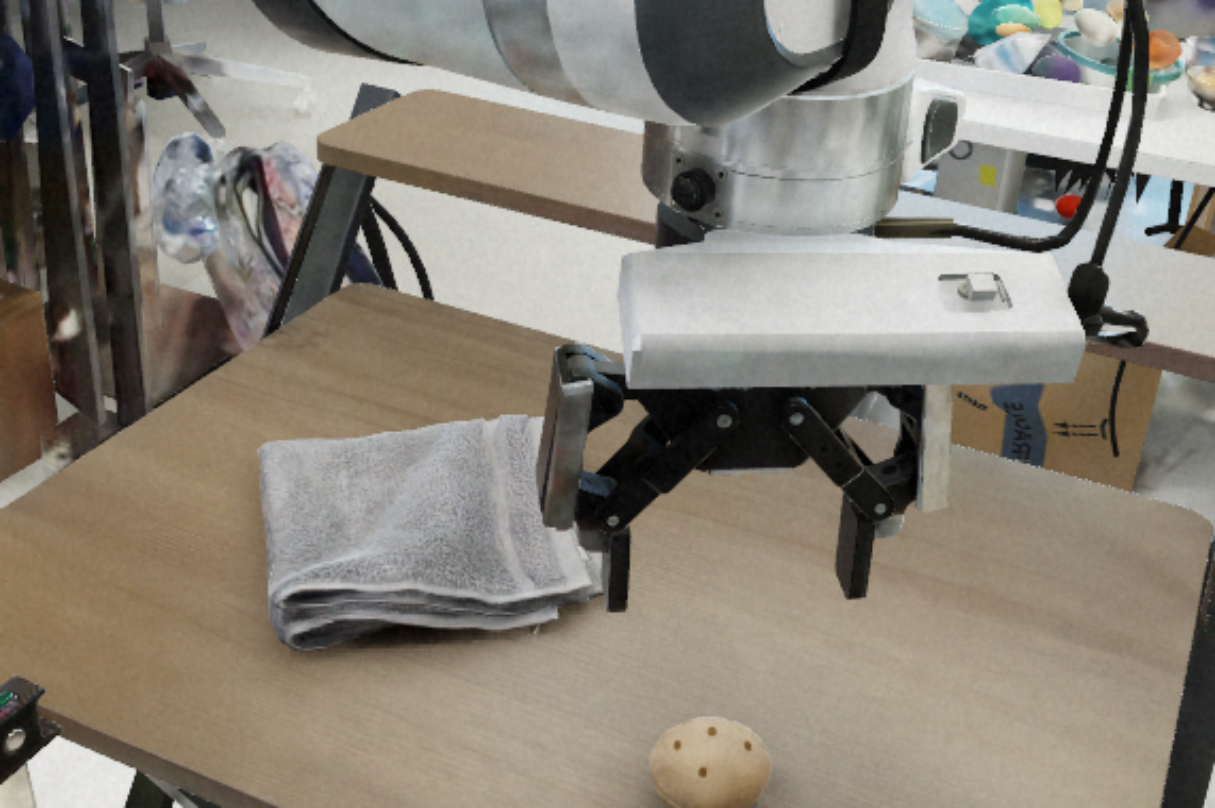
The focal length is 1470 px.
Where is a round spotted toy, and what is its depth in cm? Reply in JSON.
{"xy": [716, 758], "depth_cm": 63.9}
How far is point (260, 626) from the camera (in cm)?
75.0
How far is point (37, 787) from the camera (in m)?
1.55
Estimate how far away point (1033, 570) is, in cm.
83.6
